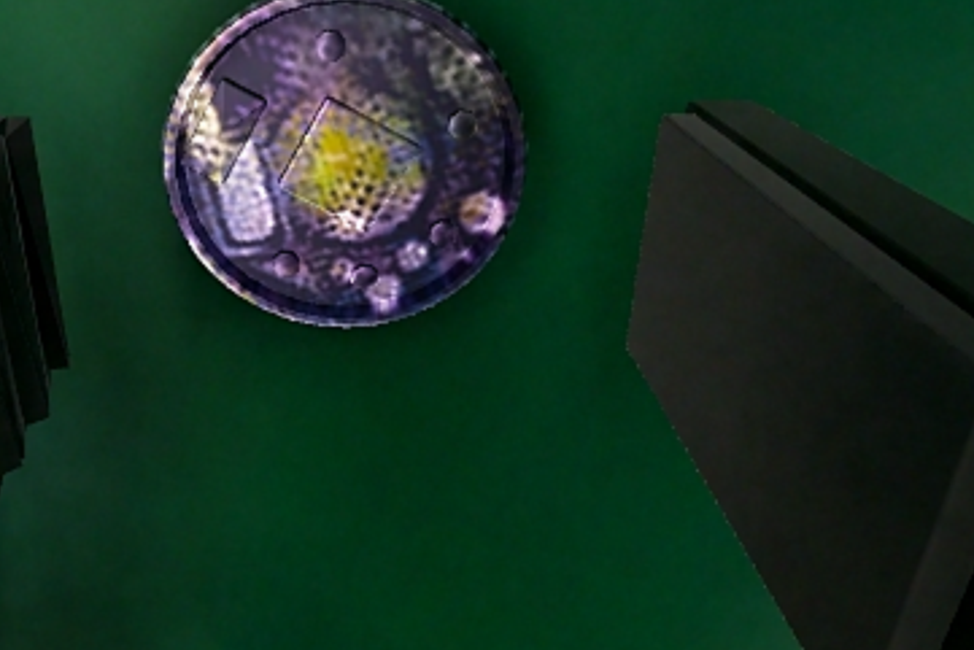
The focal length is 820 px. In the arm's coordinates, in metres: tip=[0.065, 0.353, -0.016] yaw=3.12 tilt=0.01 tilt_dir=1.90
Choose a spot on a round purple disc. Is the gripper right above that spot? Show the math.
Round purple disc: at (370, 198)
Going straight down, the gripper lands at: (346, 185)
Gap right in the image ~ 0.003 m
Gap up in the image ~ -0.002 m
Image right, in the arm's axes = (cos(yaw), sin(yaw)) = (cos(3.12), sin(3.12)) = (-1.000, 0.022)
Image up, in the arm's axes = (-sin(yaw), cos(yaw)) = (-0.022, -1.000)
Move = gap right * image right + gap up * image up = 0.003 * (-1.000, 0.022) + (-0.002) * (-0.022, -1.000) = (-0.003, 0.002) m
Goal = tip + move = (0.065, 0.353) + (-0.003, 0.002) = (0.062, 0.355) m
Distance to move = sqrt((-0.003)**2 + 0.002**2) = 0.004 m
Lined up (within 0.02 m)? 0.004 < 0.02, so yes
